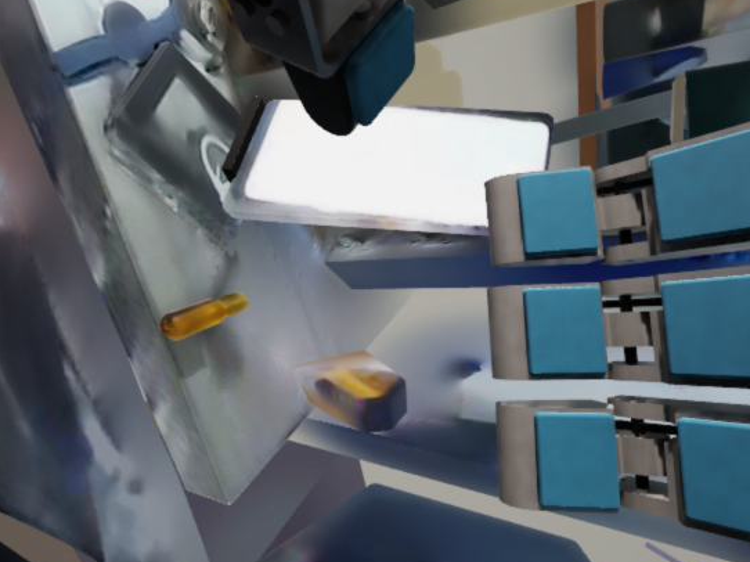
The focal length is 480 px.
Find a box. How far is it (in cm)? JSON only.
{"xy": [375, 403], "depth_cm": 32.0}
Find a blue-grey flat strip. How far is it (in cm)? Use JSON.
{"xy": [123, 36], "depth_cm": 25.1}
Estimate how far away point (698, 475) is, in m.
0.107
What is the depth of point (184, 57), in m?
0.278
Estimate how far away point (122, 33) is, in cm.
25.1
